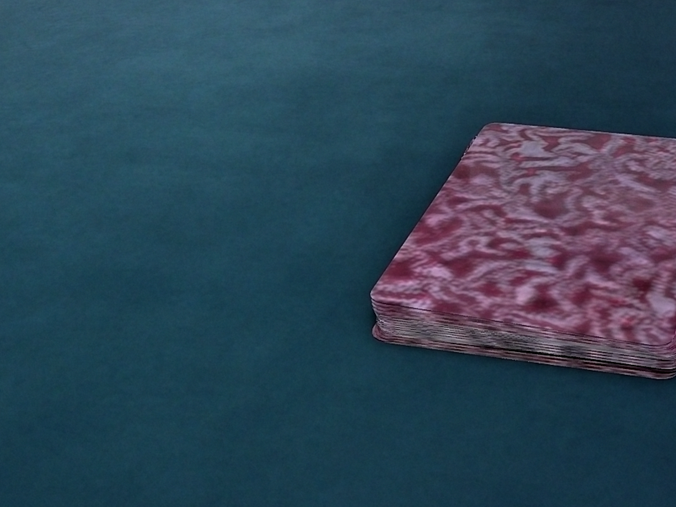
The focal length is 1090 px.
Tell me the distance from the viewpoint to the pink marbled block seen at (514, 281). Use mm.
211
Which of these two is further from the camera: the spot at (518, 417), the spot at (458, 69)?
spot at (458, 69)
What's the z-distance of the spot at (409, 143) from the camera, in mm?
284
